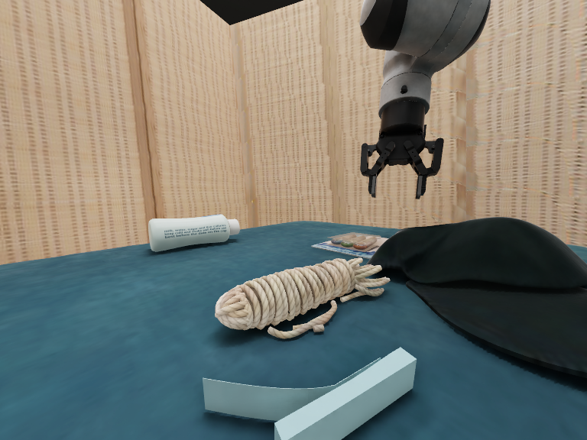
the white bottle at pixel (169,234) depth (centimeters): 41.0
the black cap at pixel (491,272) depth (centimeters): 19.0
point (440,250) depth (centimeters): 25.0
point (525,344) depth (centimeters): 13.4
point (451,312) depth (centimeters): 17.7
